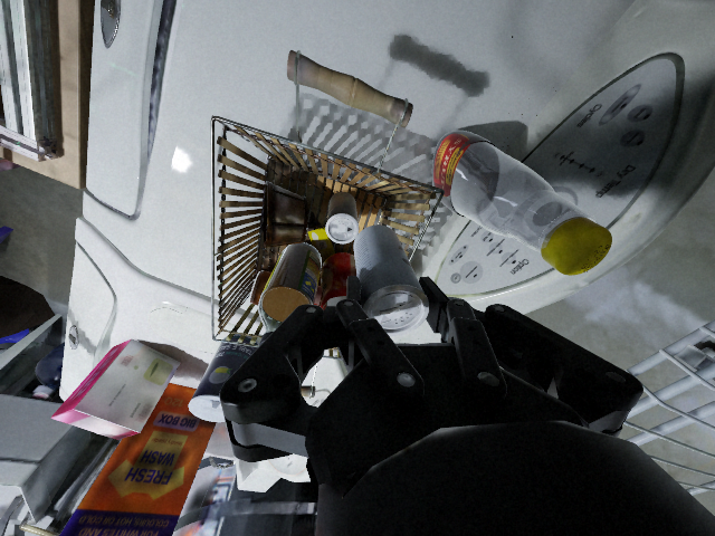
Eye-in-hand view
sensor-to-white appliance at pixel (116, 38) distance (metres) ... 0.31
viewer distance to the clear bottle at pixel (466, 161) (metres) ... 0.27
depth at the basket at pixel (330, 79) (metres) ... 0.20
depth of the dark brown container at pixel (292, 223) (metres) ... 0.32
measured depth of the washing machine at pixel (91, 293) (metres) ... 0.51
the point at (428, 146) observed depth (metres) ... 0.35
